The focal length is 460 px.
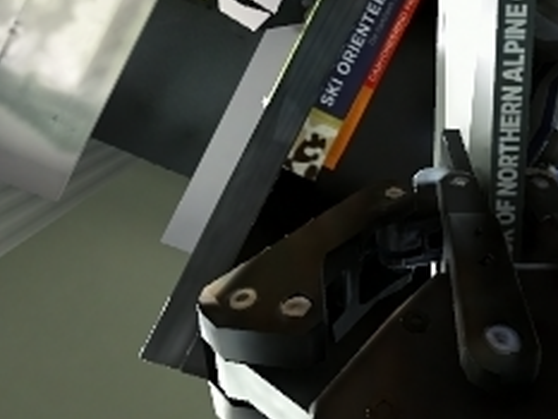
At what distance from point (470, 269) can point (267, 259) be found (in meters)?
0.040

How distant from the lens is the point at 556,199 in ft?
0.340

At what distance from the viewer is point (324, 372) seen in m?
0.086

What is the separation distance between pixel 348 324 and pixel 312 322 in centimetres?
3.4

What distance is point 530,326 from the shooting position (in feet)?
0.227

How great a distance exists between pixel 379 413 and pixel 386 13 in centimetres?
33.8

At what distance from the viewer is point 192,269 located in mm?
338

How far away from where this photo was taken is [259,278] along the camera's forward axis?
9.5cm

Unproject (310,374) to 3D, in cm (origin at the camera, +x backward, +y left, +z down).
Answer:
(-8.7, -0.7, 2.7)

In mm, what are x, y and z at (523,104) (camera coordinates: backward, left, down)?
(-96, -57, -24)

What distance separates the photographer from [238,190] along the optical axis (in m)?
0.319

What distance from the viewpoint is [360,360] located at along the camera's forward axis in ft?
0.258

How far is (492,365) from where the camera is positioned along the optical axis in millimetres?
66

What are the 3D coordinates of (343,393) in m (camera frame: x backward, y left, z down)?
(-0.074, -0.011, 0.026)

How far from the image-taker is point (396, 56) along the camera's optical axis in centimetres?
62.3

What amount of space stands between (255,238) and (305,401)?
0.453m
